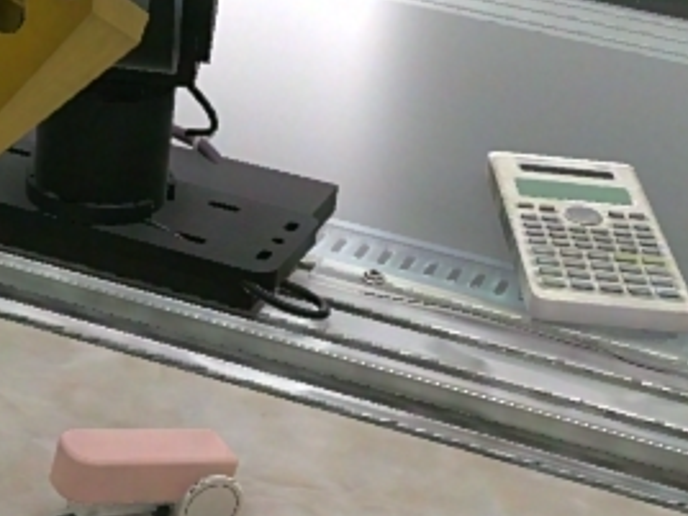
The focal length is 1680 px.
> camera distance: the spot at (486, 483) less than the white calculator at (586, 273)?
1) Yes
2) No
1) Yes
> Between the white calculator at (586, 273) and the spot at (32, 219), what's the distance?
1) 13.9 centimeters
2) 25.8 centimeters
2) 25.8 centimeters
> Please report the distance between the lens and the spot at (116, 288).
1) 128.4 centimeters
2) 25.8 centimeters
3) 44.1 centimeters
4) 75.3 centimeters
4) 75.3 centimeters
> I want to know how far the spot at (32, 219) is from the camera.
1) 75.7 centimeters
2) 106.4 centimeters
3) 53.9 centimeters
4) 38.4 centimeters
1) 75.7 centimeters
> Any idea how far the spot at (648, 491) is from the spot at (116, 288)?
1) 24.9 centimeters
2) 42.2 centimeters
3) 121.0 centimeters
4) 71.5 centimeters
1) 24.9 centimeters
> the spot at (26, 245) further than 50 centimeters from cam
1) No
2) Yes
2) Yes
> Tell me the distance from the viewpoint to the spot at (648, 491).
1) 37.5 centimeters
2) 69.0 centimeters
2) 69.0 centimeters
